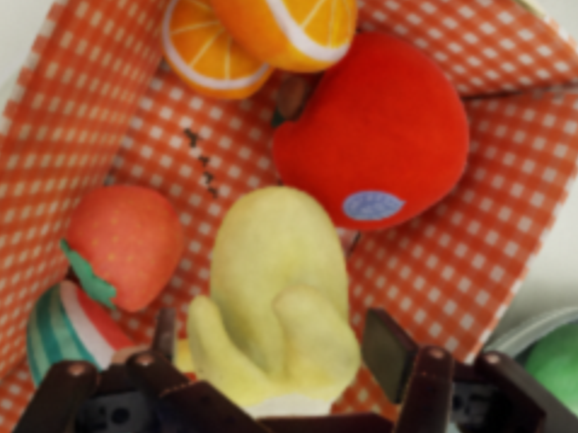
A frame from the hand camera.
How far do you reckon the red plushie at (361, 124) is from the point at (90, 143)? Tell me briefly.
Straight line: 108 mm.

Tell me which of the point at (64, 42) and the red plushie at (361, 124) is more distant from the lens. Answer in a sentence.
The red plushie at (361, 124) is further away.

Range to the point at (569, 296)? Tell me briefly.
Roughly 281 mm from the viewpoint.

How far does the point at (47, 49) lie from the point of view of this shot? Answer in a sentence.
It's roughly 112 mm from the lens.

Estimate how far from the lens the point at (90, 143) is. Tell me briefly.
172 mm from the camera.

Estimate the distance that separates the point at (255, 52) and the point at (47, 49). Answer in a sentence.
The distance is about 68 mm.

